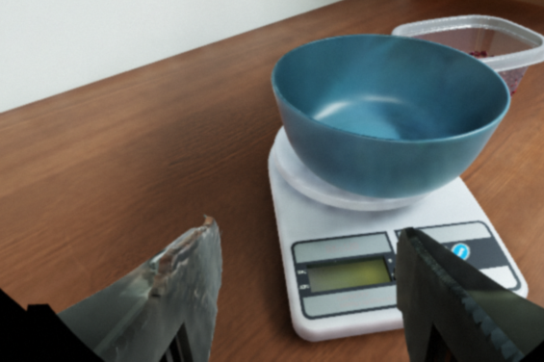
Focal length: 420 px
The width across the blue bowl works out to 15.0 cm.
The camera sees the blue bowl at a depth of 38.1 cm.
